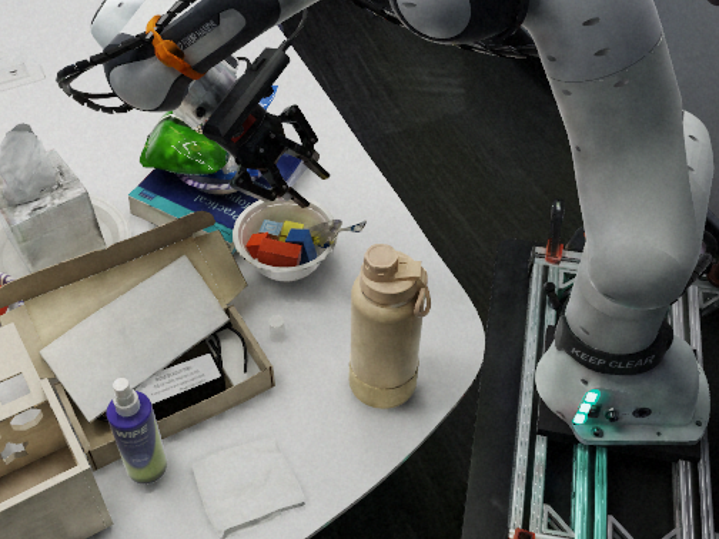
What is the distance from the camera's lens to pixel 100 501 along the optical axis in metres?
1.078

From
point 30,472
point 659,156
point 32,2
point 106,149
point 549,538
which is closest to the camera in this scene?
point 659,156

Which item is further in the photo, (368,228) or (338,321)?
(368,228)

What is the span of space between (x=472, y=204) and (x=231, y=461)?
1552 mm

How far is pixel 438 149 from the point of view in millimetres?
2740

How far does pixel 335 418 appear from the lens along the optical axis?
1.232m

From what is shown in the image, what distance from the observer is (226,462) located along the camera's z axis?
3.859ft

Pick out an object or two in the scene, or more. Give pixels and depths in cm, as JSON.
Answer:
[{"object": "wooden shape sorter box", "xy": [26, 522], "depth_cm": 102.5}, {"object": "silver utensil", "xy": [317, 233], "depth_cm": 139.4}, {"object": "open brown cardboard box", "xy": [42, 331], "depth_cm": 122.9}, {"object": "white folded napkin", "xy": [247, 489], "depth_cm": 115.8}]

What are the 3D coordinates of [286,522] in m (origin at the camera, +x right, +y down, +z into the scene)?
(-0.090, 0.312, 1.134)

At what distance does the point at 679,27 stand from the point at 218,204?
145.9cm

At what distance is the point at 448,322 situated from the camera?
4.395 ft

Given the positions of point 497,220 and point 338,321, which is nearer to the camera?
point 338,321

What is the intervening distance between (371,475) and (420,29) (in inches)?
23.90

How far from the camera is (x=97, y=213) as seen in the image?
1461 millimetres

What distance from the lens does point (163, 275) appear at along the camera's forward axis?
1.283m

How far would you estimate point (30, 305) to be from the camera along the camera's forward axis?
48.73 inches

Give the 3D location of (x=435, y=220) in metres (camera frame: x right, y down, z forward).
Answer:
(0.211, -0.136, 2.548)

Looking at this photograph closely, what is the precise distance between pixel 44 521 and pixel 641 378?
712mm
